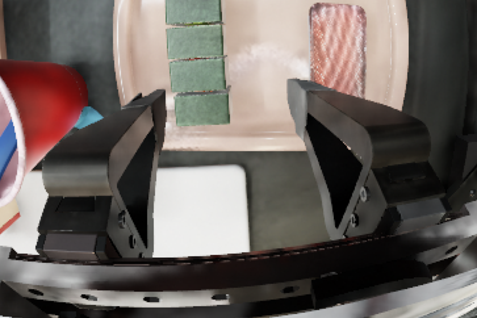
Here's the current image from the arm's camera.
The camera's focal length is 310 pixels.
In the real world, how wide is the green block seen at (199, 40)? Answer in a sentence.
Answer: The true width of the green block seen at (199, 40) is 2.0 centimeters.
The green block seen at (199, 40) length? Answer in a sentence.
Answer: End to end, the green block seen at (199, 40) spans about 3.7 centimeters.
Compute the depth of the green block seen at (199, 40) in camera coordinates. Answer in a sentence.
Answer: From the lens, the green block seen at (199, 40) is about 19.2 centimeters away.
